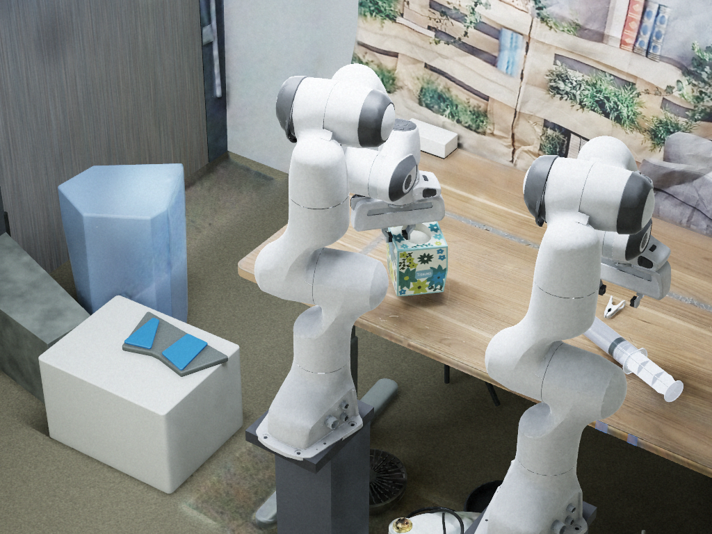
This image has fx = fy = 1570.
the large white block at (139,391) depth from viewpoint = 4.11 metres
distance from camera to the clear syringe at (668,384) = 3.21 metres
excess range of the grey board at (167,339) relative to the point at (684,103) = 0.74 metres
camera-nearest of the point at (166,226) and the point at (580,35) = The point at (580,35)
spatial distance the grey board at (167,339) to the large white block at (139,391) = 0.20 metres
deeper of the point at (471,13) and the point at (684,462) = The point at (471,13)
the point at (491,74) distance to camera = 3.81 metres
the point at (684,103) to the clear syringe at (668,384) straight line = 0.69 metres
